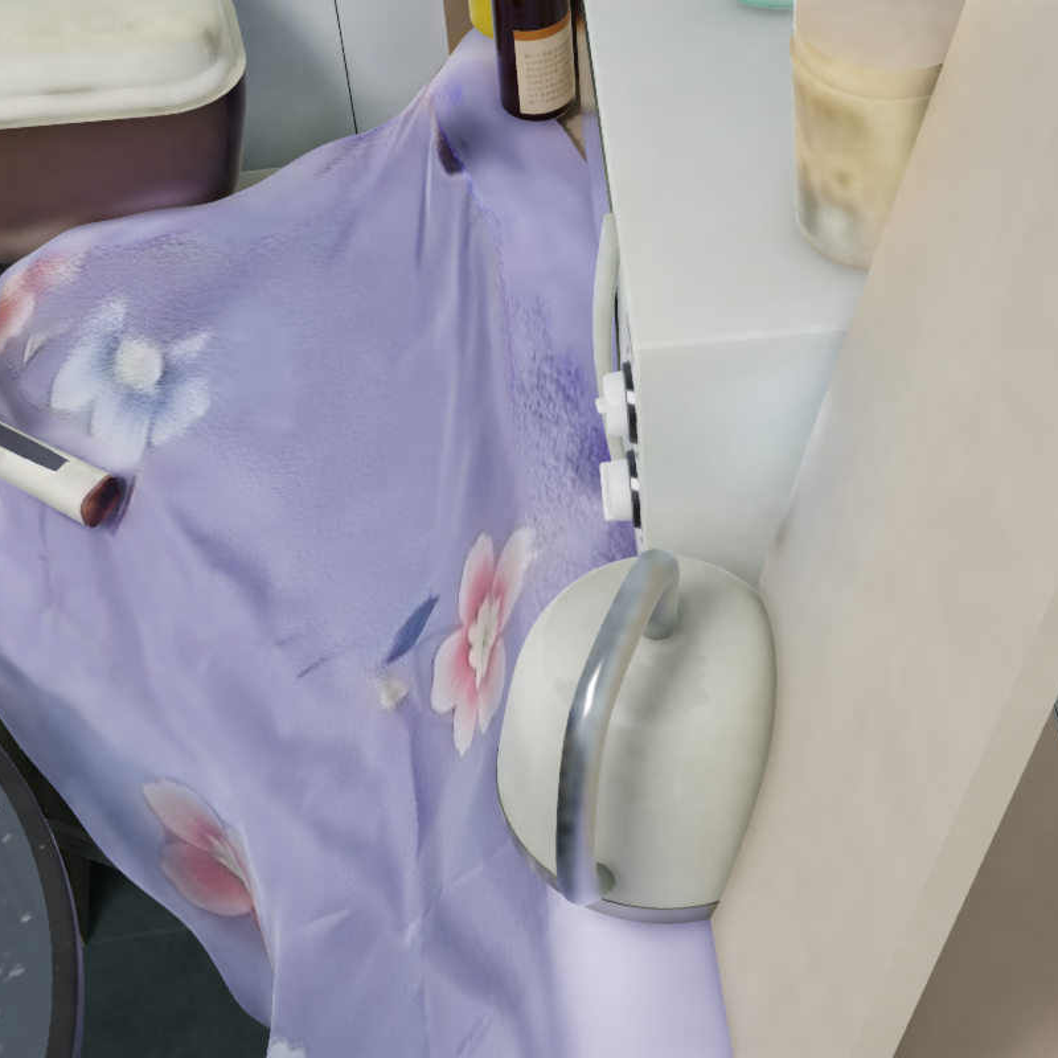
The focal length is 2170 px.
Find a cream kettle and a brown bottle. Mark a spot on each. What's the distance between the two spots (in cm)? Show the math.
Cream kettle: at (589, 712), depth ≈ 111.6 cm
Brown bottle: at (546, 58), depth ≈ 168.2 cm
Difference in the image plane ≈ 46.0 cm
Depth difference = 168.2 - 111.6 = 56.6 cm
Straight-line distance = sqrt(difference in the image plane^2 + depth difference^2) = sqrt(46.0^2 + 56.6^2) = 72.9 cm
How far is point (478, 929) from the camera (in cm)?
136.6
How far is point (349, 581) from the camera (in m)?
1.68
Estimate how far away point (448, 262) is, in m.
1.71
